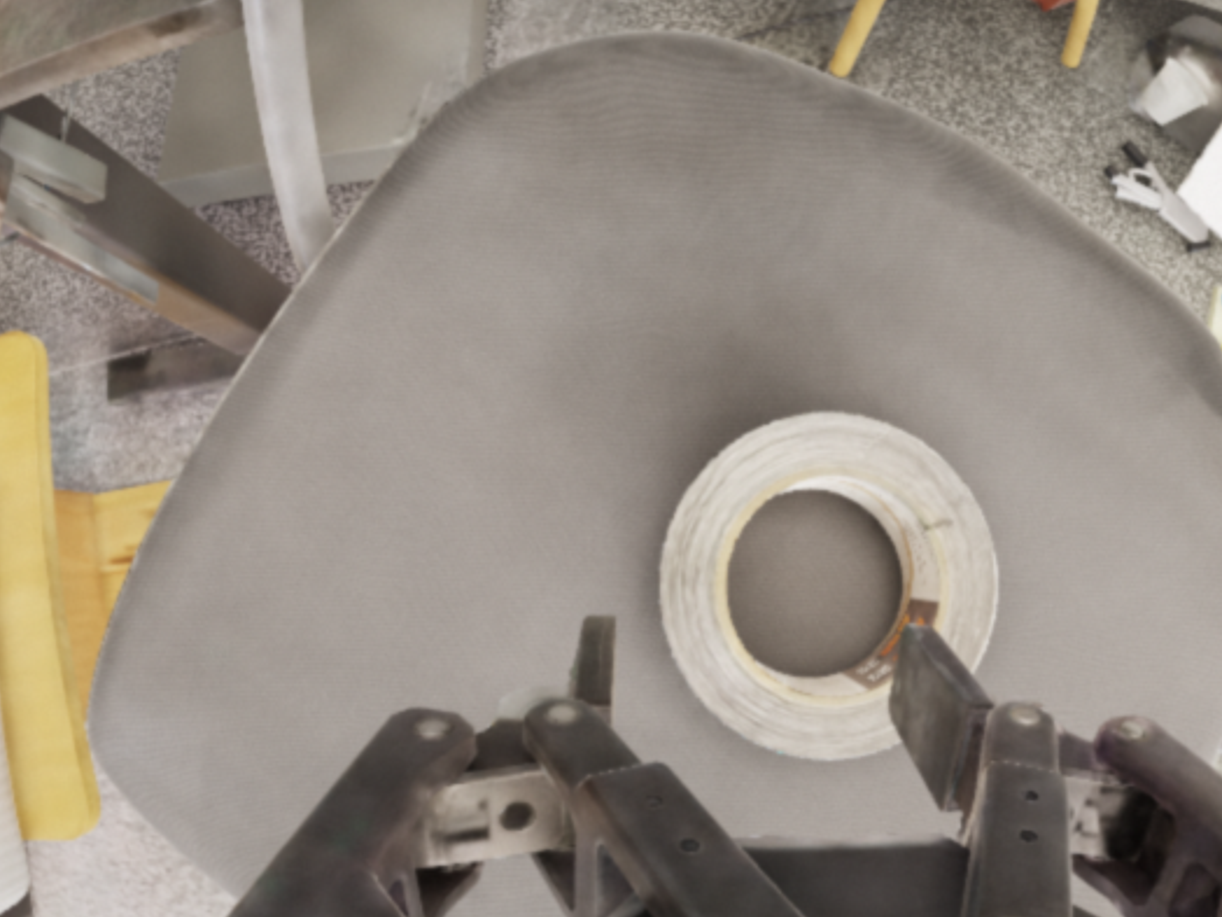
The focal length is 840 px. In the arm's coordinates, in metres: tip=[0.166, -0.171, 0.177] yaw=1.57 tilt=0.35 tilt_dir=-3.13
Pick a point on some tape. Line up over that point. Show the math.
Tape: pixel (798, 712)
Going straight down, the gripper lands at: (705, 619)
Offset right in the image ~ 0.033 m
Offset up in the image ~ -0.031 m
Image right, in the arm's axes = (cos(yaw), sin(yaw)) = (cos(1.57), sin(1.57)) = (0.001, 1.000)
Image up, in the arm's axes = (-sin(yaw), cos(yaw)) = (-1.000, 0.001)
Move = offset right * image right + offset up * image up = 0.033 * (0.001, 1.000) + (-0.031) * (-1.000, 0.001) = (0.031, 0.033) m
New position = tip + move = (0.166, -0.171) + (0.031, 0.033) = (0.197, -0.138) m
Distance to move = sqrt(0.031**2 + 0.033**2) = 0.045 m
Lined up already (within 0.02 m)? 0.045 >= 0.02, so no
